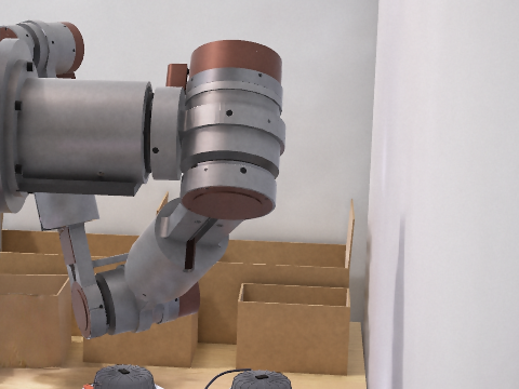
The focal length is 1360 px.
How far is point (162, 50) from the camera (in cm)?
214.7
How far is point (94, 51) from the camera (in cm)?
215.9
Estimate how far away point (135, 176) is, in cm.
132.6
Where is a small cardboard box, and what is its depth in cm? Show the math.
Position in the image: (309, 341)
Endpoints: (236, 326), (349, 332)
Apparent size = √((349 − 236)² + (332 − 326)²) = 113 px
Actual size ≈ 15.9 cm
Distance = focal length × actual size ÷ apparent size = 1360 × 15.9 ÷ 113 = 191.4 cm
